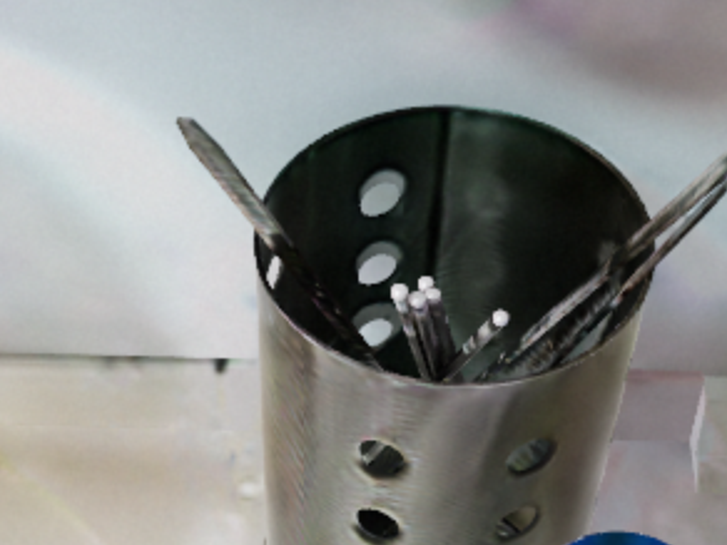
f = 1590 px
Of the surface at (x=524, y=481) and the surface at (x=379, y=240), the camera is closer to the surface at (x=524, y=481).
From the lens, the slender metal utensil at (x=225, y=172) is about 363 millimetres away.
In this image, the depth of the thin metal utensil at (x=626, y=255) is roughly 390 millimetres.
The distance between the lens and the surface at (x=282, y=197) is 417 millimetres.
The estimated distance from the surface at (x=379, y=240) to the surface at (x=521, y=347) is 56 millimetres.
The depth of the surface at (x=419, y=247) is 470 millimetres.
